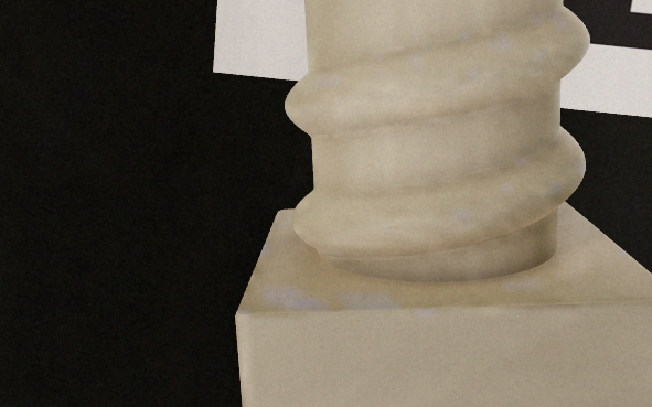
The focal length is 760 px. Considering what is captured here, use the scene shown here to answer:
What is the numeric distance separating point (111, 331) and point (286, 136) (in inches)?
2.01

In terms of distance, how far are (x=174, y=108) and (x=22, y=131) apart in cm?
2.8

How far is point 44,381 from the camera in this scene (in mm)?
149

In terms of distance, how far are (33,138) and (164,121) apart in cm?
2.4

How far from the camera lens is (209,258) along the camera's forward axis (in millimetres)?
142

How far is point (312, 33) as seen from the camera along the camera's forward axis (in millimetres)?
58

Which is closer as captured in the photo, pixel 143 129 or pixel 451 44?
pixel 451 44

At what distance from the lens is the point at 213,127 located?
0.136 meters

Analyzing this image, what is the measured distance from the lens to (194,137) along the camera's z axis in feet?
0.448

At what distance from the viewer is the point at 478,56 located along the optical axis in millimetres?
50

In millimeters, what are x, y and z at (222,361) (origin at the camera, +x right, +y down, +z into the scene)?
(-20, 30, 147)

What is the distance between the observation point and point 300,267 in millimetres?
60

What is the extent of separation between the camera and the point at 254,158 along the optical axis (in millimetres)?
137

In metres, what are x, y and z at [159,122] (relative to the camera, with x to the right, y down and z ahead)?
(-0.030, -0.014, 0.136)

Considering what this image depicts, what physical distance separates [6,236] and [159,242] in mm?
29

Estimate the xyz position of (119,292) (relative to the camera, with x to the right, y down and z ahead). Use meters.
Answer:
(-0.039, 0.017, 0.144)

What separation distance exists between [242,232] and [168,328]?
0.024 meters

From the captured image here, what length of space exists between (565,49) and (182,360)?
112 millimetres

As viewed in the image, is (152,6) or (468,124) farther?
(152,6)

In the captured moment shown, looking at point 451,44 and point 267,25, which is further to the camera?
point 267,25

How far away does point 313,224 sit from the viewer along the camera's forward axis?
58 mm
